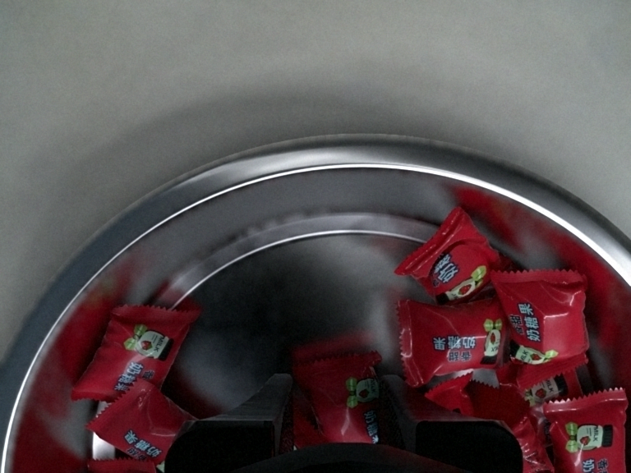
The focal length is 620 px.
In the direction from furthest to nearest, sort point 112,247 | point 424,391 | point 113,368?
1. point 424,391
2. point 113,368
3. point 112,247

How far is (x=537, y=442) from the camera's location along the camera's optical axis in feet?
0.67

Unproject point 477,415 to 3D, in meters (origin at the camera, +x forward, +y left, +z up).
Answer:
(0.215, -0.056, -0.062)

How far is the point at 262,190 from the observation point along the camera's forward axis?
181 mm

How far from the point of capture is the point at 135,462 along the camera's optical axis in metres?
0.21

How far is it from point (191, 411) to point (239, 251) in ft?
0.20

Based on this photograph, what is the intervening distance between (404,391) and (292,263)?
58 millimetres

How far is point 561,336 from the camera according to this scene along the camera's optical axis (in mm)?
199

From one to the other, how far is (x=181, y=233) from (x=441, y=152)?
0.08m

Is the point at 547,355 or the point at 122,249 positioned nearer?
the point at 122,249

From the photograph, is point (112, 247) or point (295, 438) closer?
point (112, 247)

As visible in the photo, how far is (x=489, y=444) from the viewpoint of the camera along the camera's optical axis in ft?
0.46

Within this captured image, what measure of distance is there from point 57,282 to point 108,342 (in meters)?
0.03

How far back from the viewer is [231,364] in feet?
0.72

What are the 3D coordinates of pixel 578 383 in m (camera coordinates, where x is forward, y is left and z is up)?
(0.214, -0.091, -0.051)

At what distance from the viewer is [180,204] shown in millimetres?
174

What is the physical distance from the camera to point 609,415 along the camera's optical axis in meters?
0.21
